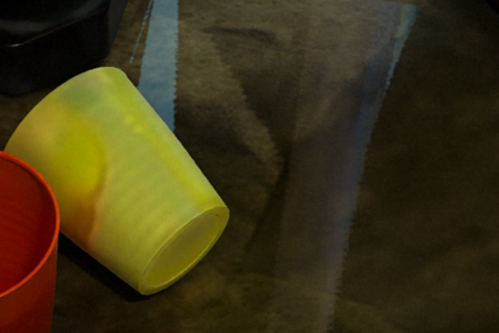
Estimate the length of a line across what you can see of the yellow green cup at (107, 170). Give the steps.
True span ≈ 10.3 cm
Endpoints: (47, 95), (188, 271)
Apparent span = √((188 − 47)² + (271 − 95)²) = 226 px
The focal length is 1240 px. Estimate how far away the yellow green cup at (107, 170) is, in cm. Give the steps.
Depth = focal length × true span / apparent span = 1240 × 10.3 / 226 = 56.5 cm
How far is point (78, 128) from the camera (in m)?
0.54
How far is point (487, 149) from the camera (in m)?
0.65
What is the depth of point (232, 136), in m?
0.64
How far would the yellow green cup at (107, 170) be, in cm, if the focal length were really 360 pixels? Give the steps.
Depth = focal length × true span / apparent span = 360 × 10.3 / 226 = 16.4 cm
